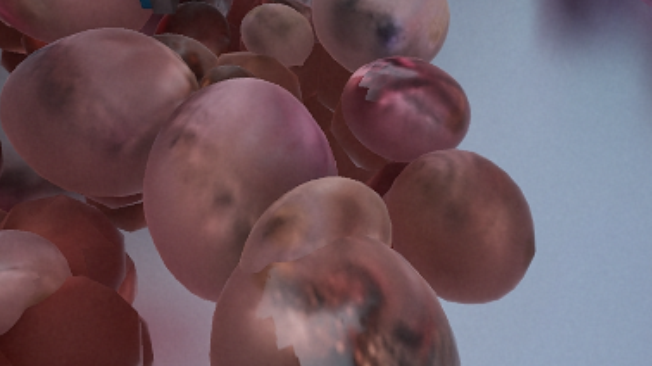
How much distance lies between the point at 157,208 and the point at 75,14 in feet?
0.241

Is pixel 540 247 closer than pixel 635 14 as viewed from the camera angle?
No

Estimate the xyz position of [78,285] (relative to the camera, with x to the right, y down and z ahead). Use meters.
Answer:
(-0.054, 0.022, 0.137)

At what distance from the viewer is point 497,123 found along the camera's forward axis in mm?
166

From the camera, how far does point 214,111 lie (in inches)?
5.02

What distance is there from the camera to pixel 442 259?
4.36 inches

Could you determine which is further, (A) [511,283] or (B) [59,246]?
(B) [59,246]

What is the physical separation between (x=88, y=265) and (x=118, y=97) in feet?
0.138

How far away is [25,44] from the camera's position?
0.250 m

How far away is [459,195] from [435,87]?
0.128 ft

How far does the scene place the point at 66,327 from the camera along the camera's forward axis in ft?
0.420

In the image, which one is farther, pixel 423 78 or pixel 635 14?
pixel 423 78

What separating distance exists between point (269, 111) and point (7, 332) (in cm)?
7.1

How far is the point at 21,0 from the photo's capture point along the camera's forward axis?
16.5cm

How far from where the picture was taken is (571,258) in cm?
12.3

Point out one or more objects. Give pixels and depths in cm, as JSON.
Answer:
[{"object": "shallot", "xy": [123, 76], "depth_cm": 14.0}]

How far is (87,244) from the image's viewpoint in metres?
0.152

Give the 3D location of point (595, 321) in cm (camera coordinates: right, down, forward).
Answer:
(5.1, 2.6, 11.3)
